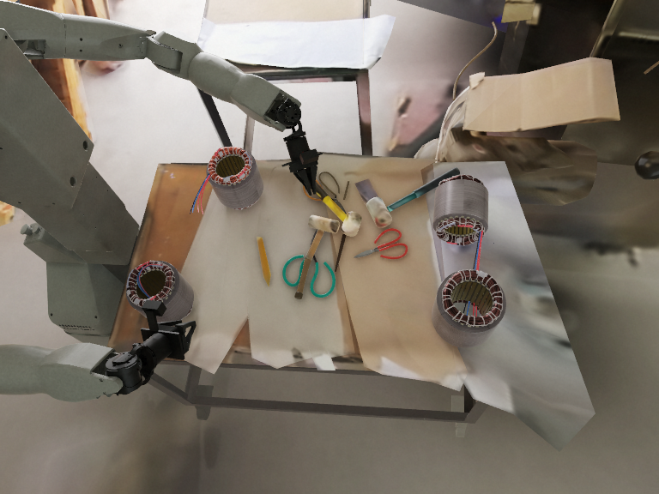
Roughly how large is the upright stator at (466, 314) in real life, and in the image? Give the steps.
Physical size ~ 20.4 cm
Edge pixels: (457, 347), (480, 271)
Apparent size = sqrt((480 - 457)**2 + (347 - 271)**2) = 79 px
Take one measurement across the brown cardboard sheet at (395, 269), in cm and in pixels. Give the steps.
Physical size ~ 27.1 cm
Edge pixels: (341, 277), (438, 264)
Apparent size = sqrt((438 - 341)**2 + (277 - 264)**2) = 98 px
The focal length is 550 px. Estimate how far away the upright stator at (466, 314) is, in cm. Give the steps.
Distance from the camera = focal length * physical size / apparent size = 550 * 20.4 / 79 = 142.0 cm
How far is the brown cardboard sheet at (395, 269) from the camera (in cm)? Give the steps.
Distance from the camera = focal length * physical size / apparent size = 550 * 27.1 / 98 = 152.1 cm
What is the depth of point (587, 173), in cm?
211.4
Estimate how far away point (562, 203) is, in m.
2.191
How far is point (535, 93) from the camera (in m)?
1.918
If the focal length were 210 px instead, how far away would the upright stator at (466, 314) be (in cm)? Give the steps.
Distance from the camera = focal length * physical size / apparent size = 210 * 20.4 / 79 = 54.2 cm
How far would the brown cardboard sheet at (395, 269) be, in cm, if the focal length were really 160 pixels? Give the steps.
Distance from the camera = focal length * physical size / apparent size = 160 * 27.1 / 98 = 44.2 cm
